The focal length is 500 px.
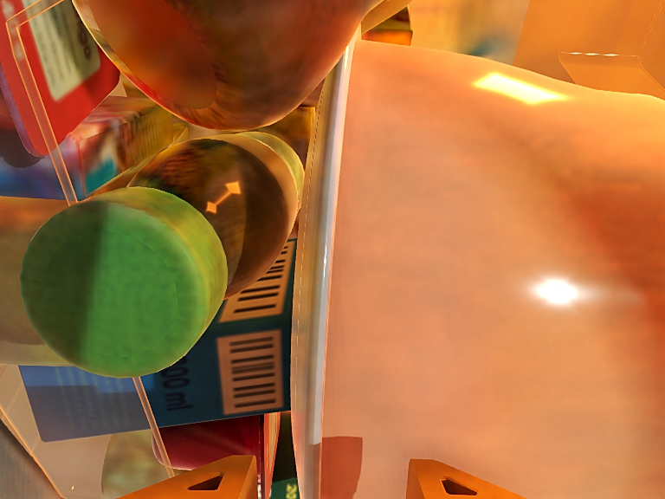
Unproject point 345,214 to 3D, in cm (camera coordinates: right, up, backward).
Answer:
(0.3, 0.7, -9.9)

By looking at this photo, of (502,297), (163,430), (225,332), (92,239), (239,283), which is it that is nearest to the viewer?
(92,239)

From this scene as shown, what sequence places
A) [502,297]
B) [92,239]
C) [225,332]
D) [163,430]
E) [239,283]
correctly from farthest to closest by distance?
[163,430], [225,332], [239,283], [502,297], [92,239]

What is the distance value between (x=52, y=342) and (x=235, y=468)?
1.45 inches

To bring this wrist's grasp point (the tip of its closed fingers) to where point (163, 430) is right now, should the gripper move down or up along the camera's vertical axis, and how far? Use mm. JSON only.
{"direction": "down", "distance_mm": 23}

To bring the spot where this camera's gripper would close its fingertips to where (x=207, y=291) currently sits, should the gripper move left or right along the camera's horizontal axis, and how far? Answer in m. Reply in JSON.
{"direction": "left", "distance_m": 0.020}

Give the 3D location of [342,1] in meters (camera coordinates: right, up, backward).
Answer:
(0.002, 0.043, -0.086)

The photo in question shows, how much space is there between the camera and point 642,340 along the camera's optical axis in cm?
10.2

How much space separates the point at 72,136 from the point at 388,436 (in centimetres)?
8.8

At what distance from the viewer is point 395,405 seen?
0.099 meters

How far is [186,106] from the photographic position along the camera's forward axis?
0.097m

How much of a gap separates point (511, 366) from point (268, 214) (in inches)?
2.61

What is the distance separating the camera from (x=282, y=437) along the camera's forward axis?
218 mm

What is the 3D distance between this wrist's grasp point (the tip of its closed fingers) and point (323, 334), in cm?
2.5

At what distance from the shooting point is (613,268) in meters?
0.102

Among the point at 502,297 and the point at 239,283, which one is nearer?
the point at 502,297

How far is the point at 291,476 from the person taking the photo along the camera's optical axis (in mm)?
210

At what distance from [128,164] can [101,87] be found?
0.020 m

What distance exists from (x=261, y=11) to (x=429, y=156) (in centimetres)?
4.6

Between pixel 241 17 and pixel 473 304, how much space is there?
6.6 cm

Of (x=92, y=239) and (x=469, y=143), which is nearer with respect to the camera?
(x=92, y=239)

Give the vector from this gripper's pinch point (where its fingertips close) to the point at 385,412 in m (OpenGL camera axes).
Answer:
(0.011, 0.009, -0.008)

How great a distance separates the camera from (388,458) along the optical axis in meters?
0.103

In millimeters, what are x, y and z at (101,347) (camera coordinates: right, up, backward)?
(-38, -16, -82)

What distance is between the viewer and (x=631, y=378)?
103mm

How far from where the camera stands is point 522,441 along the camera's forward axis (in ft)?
0.337
